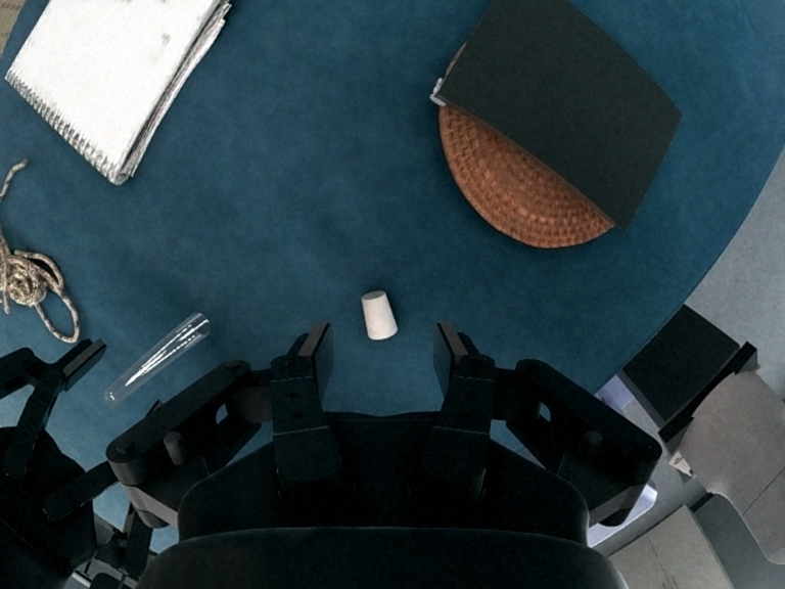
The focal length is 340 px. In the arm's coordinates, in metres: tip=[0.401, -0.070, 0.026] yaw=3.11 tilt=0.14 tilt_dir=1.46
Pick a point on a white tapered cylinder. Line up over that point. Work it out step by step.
White tapered cylinder: at (378, 302)
Spot straight below the gripper: (385, 282)
Gap right in the picture ≈ -0.004 m
Gap up in the picture ≈ -0.007 m
Picture right, in the arm's axes = (cos(yaw), sin(yaw)) = (cos(3.11), sin(3.11)) = (-1.000, 0.032)
Picture up, in the arm's axes = (-sin(yaw), cos(yaw)) = (-0.032, -1.000)
Move = gap right * picture right + gap up * picture up = -0.004 * (-1.000, 0.032) + (-0.007) * (-0.032, -1.000) = (0.004, 0.007) m
Goal = tip + move = (0.401, -0.070) + (0.004, 0.007) = (0.405, -0.063) m
Distance to move = sqrt(0.004^2 + 0.007^2) = 0.008 m
Lined up to begin with (within 0.02 m)? 0.008 < 0.02, so yes
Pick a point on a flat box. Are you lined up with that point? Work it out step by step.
Flat box: at (628, 132)
Spot straight below the gripper: (385, 282)
Gap right in the picture ≈ 0.147 m
Gap up in the picture ≈ 0.111 m
Picture right, in the arm's axes = (cos(yaw), sin(yaw)) = (cos(3.11), sin(3.11)) = (-1.000, 0.032)
Picture up, in the arm's axes = (-sin(yaw), cos(yaw)) = (-0.032, -1.000)
Move = gap right * picture right + gap up * picture up = 0.147 * (-1.000, 0.032) + 0.111 * (-0.032, -1.000) = (-0.151, -0.106) m
Goal = tip + move = (0.401, -0.070) + (-0.151, -0.106) = (0.250, -0.176) m
Distance to move = sqrt((-0.151)^2 + (-0.106)^2) = 0.184 m
Lined up (within 0.02 m)? 0.184 >= 0.02, so no
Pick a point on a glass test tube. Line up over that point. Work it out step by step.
Glass test tube: at (164, 349)
Spot straight below the gripper: (385, 282)
Gap right in the picture ≈ -0.174 m
Gap up in the picture ≈ -0.048 m
Picture right, in the arm's axes = (cos(yaw), sin(yaw)) = (cos(3.11), sin(3.11)) = (-1.000, 0.032)
Picture up, in the arm's axes = (-sin(yaw), cos(yaw)) = (-0.032, -1.000)
Move = gap right * picture right + gap up * picture up = -0.174 * (-1.000, 0.032) + (-0.048) * (-0.032, -1.000) = (0.176, 0.042) m
Goal = tip + move = (0.401, -0.070) + (0.176, 0.042) = (0.577, -0.028) m
Distance to move = sqrt(0.176^2 + 0.042^2) = 0.181 m
Lined up to begin with (within 0.02 m)? 0.181 >= 0.02, so no
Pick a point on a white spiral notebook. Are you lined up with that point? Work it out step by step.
White spiral notebook: at (117, 104)
Spot straight below the gripper: (385, 282)
Gap right in the picture ≈ -0.185 m
Gap up in the picture ≈ 0.139 m
Picture right, in the arm's axes = (cos(yaw), sin(yaw)) = (cos(3.11), sin(3.11)) = (-1.000, 0.032)
Picture up, in the arm's axes = (-sin(yaw), cos(yaw)) = (-0.032, -1.000)
Move = gap right * picture right + gap up * picture up = -0.185 * (-1.000, 0.032) + 0.139 * (-0.032, -1.000) = (0.181, -0.145) m
Goal = tip + move = (0.401, -0.070) + (0.181, -0.145) = (0.582, -0.215) m
Distance to move = sqrt(0.181^2 + (-0.145)^2) = 0.232 m
Lined up (within 0.02 m)? 0.232 >= 0.02, so no
